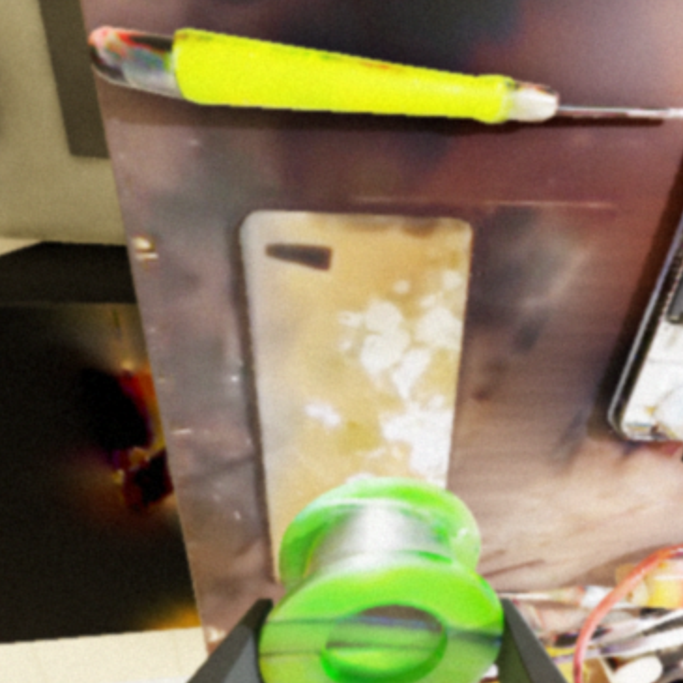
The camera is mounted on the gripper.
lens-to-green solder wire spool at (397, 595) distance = 82 mm
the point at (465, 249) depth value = 117 mm
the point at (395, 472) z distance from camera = 164 mm
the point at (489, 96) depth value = 88 mm
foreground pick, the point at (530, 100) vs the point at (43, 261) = The point at (530, 100)
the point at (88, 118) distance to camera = 572 mm
